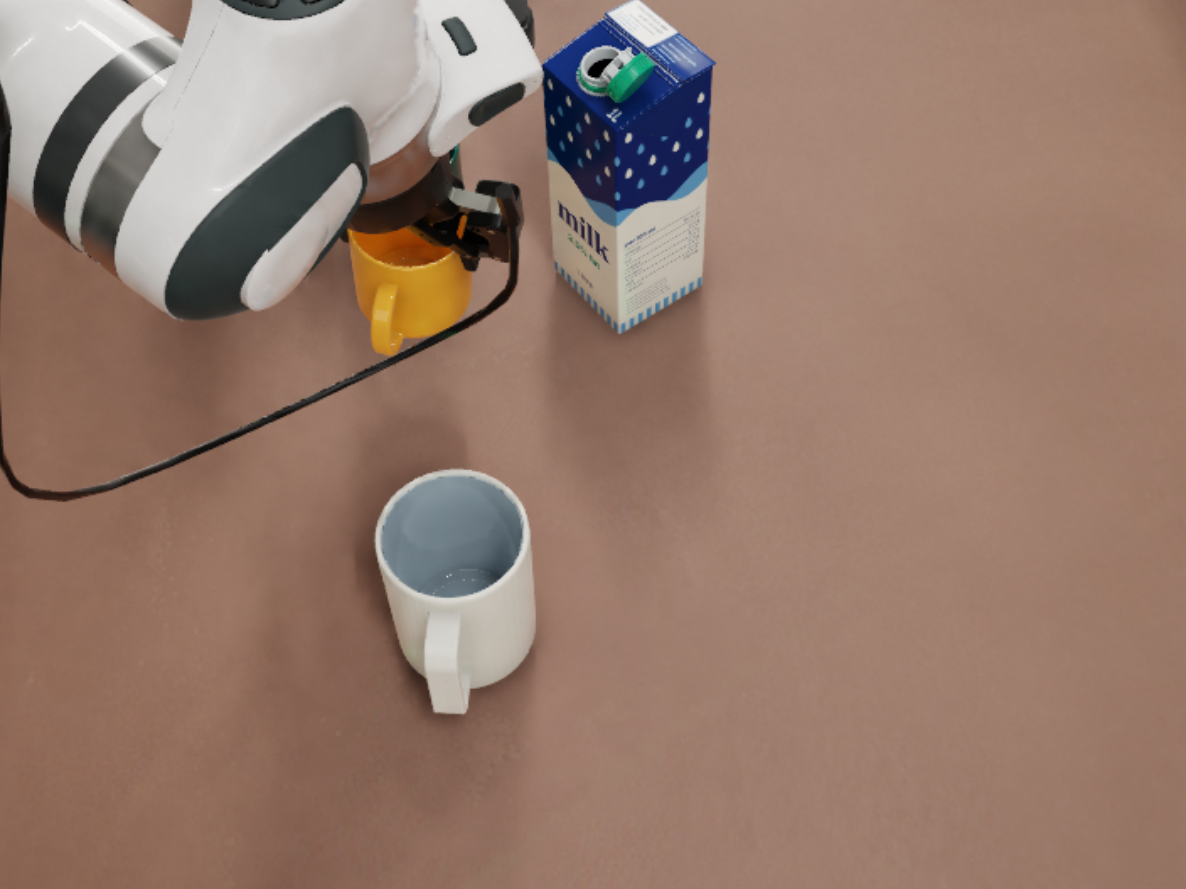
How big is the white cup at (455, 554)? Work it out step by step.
Real span ≈ 12.4 cm
Edge pixels: (434, 471), (490, 683)
Span in pixels = √((490 - 434)² + (683 - 471)²) = 219 px
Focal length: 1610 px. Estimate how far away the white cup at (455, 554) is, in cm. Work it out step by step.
Depth = focal length · real span / span in pixels = 1610 · 12.4 / 219 = 91.2 cm
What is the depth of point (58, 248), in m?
1.138
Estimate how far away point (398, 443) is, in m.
1.010
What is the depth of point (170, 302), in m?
0.641
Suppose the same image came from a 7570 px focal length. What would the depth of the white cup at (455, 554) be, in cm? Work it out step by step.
Depth = focal length · real span / span in pixels = 7570 · 12.4 / 219 = 428.6 cm
